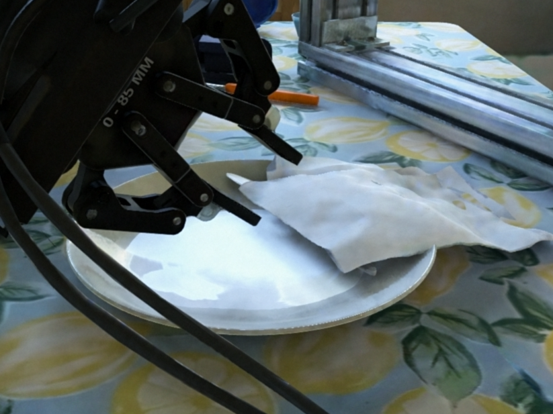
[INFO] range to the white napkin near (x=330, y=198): 47.0 centimetres
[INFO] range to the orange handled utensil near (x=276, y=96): 76.2 centimetres
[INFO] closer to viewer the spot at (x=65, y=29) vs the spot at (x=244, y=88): the spot at (x=65, y=29)
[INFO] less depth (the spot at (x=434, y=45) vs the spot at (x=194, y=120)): the spot at (x=194, y=120)
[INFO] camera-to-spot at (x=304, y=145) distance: 65.9 centimetres
